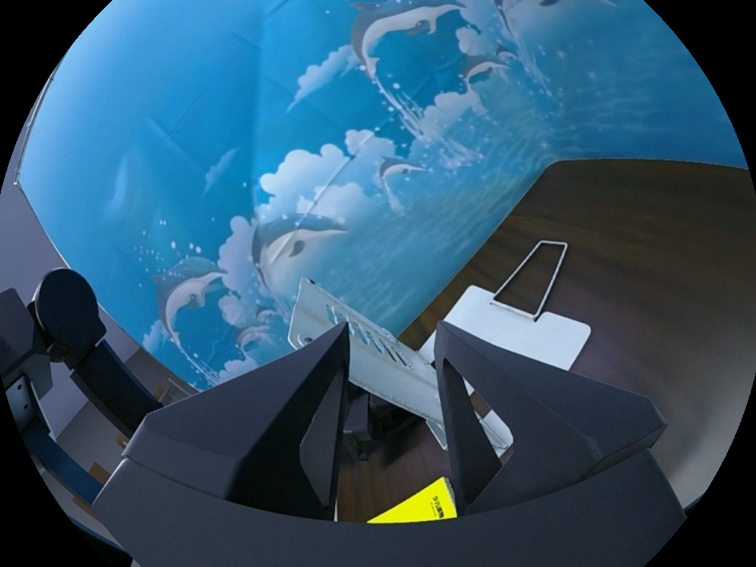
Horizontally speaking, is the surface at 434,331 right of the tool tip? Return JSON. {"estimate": true}
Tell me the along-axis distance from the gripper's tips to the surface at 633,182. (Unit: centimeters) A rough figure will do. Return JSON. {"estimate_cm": 15}
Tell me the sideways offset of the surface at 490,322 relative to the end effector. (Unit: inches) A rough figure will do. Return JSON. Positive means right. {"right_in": 5}
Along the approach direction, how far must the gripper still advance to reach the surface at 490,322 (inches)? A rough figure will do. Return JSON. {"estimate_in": 6}
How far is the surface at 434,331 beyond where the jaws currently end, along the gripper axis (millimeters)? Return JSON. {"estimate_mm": 226}
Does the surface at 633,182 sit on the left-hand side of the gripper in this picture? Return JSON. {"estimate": false}
